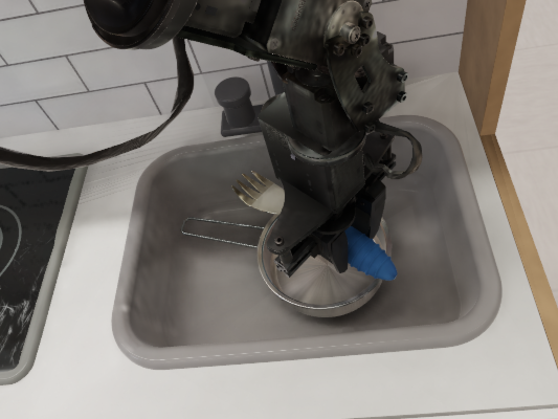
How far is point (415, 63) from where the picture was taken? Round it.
40 centimeters
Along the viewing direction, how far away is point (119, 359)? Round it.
32 centimeters
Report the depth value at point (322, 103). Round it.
21 centimeters
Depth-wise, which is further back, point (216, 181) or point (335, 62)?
Point (216, 181)
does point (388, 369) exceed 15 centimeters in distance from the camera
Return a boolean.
True
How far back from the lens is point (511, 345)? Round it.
28 centimeters
